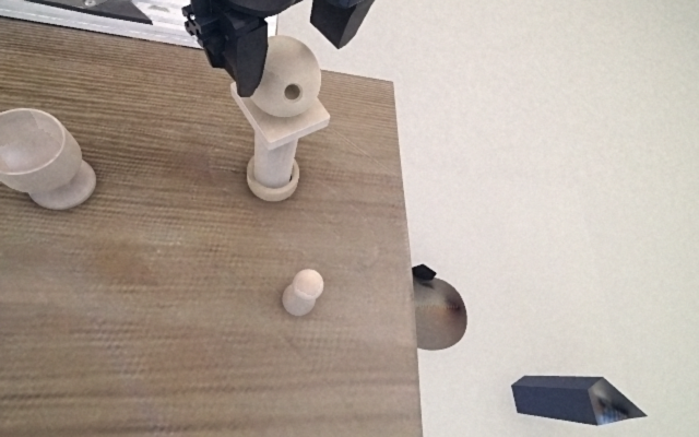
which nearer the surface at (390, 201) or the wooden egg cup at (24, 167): The wooden egg cup at (24, 167).
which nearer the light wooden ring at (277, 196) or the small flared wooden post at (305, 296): The small flared wooden post.
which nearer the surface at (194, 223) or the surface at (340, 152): The surface at (194, 223).
